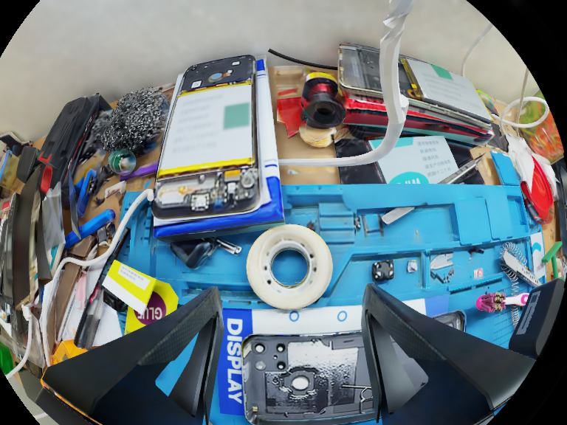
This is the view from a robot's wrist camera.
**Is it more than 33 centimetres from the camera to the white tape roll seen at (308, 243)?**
no

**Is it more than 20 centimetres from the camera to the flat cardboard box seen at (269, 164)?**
no

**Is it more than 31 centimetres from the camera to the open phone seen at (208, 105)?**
no

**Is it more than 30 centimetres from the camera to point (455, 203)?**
no

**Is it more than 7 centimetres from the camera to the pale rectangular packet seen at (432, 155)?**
yes

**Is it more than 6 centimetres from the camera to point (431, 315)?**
yes

